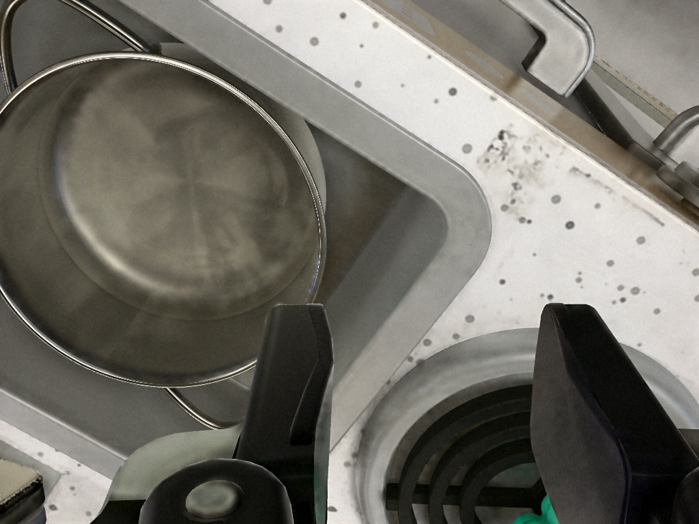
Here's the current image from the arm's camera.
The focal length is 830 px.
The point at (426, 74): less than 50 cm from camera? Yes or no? yes
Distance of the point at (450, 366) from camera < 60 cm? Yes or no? yes
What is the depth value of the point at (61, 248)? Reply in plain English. The distance between the lens and the point at (61, 248) is 35 cm.
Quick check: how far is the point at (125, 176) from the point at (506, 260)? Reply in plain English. Straight-line distance, the point at (125, 176) to the point at (506, 260): 17 cm.
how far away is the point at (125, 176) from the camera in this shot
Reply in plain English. Along the camera's viewing axis, the point at (125, 176) is 35 cm out.
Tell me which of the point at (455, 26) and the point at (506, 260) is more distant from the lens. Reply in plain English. Ranking the point at (455, 26) and the point at (506, 260) by depth, the farther comes out as the point at (455, 26).
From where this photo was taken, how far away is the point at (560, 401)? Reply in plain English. Along the camera's viewing axis, the point at (560, 401) is 10 cm out.
